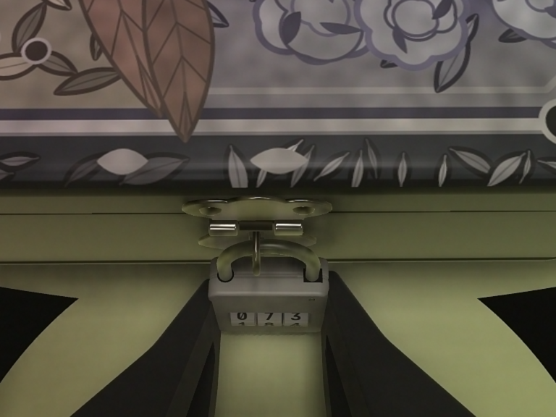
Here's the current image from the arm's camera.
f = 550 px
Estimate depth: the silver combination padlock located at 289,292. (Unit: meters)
Estimated at 0.114 metres.
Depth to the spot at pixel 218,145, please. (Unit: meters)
The depth is 0.077 metres.
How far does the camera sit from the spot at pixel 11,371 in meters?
0.135 metres.
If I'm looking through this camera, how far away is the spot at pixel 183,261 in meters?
That's 0.140 metres.
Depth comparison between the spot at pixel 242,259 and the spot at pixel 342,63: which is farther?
That would be the spot at pixel 242,259.
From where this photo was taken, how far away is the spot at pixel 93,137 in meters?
Looks like 0.077 metres.
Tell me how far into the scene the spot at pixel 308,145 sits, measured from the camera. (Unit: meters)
Its depth is about 0.077 metres.
